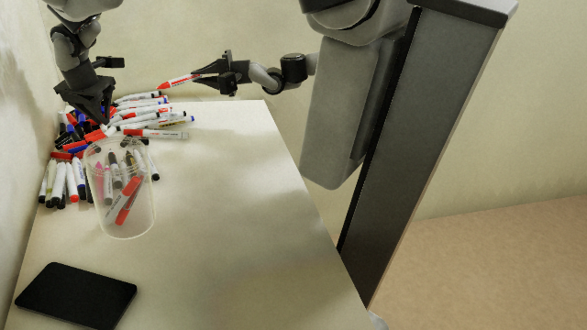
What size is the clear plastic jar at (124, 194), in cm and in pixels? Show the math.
Actual span ≈ 19.0 cm
Opposite edges: (110, 136), (135, 237)
Apparent span = √((135 - 110)² + (237 - 136)²) = 104 px
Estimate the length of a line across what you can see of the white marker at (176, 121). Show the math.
Actual span ≈ 13.0 cm
Opposite edges: (145, 127), (194, 118)
Apparent span = √((194 - 145)² + (127 - 118)²) = 50 px
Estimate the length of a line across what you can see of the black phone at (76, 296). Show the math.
Actual span ≈ 16.5 cm
Opposite edges: (29, 283), (125, 310)
Apparent span = √((125 - 29)² + (310 - 283)²) = 100 px
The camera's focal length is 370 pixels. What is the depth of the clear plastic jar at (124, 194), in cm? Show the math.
Distance = focal length × actual span / apparent span = 370 × 19.0 / 104 = 67.6 cm
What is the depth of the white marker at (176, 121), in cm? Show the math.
Distance = focal length × actual span / apparent span = 370 × 13.0 / 50 = 96.2 cm
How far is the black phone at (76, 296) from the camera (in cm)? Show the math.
Distance = focal length × actual span / apparent span = 370 × 16.5 / 100 = 61.0 cm
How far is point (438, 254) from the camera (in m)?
1.76
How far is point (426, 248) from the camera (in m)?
1.78
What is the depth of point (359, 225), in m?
0.74
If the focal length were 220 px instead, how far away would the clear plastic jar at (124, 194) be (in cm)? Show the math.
Distance = focal length × actual span / apparent span = 220 × 19.0 / 104 = 40.2 cm
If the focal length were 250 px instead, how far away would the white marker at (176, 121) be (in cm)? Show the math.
Distance = focal length × actual span / apparent span = 250 × 13.0 / 50 = 65.0 cm
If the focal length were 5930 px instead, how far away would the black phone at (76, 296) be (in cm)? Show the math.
Distance = focal length × actual span / apparent span = 5930 × 16.5 / 100 = 978.5 cm
